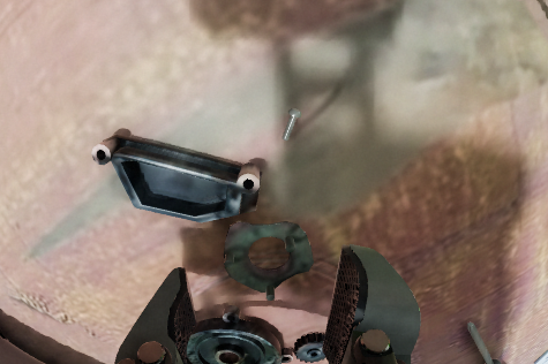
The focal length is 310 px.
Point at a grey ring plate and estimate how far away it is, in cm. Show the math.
Location: (294, 263)
Edges: (224, 259), (313, 261)
Size in pixels = sqrt((313 - 224)**2 + (261 - 259)**2) = 89 px
Physical size ~ 3.9 cm
Distance = focal length * physical size / size in pixels = 310 * 3.9 / 89 = 13.6 cm
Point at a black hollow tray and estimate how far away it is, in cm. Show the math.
Location: (196, 191)
Edges: (114, 169), (258, 199)
Size in pixels = sqrt((258 - 114)**2 + (199 - 169)**2) = 147 px
Physical size ~ 5.5 cm
Distance = focal length * physical size / size in pixels = 310 * 5.5 / 147 = 11.6 cm
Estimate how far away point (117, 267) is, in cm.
14.1
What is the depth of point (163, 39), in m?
0.093
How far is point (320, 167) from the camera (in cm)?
11.6
